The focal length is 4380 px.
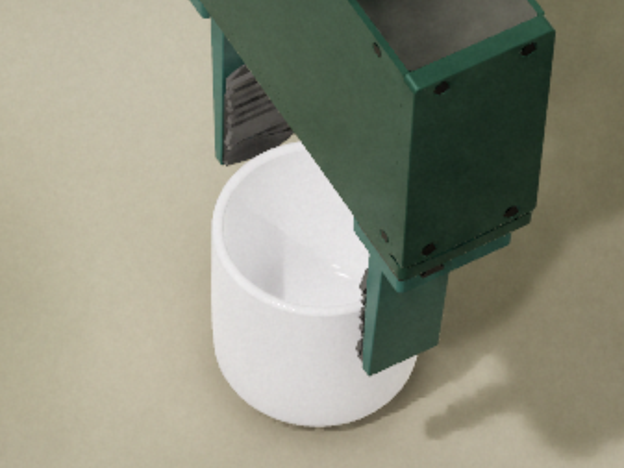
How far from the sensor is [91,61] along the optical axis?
1.444 m

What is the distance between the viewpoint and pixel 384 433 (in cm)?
136.1

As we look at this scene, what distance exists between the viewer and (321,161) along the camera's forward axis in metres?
1.235

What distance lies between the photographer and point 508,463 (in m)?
1.355

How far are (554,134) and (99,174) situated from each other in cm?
14.9

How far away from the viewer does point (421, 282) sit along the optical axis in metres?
1.233

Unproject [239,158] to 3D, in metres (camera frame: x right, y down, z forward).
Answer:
(-0.022, -0.023, 1.349)

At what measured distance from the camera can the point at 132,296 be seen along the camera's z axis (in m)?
1.389

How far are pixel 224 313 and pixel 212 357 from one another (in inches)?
1.76

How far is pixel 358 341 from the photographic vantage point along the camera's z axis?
4.274 feet

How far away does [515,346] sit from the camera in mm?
1381

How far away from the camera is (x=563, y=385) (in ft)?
4.504

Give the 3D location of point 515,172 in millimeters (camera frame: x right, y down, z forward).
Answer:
(56, -17, 1204)

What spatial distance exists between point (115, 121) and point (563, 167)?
0.146 metres

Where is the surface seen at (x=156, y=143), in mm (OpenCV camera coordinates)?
(-51, -30, 1425)
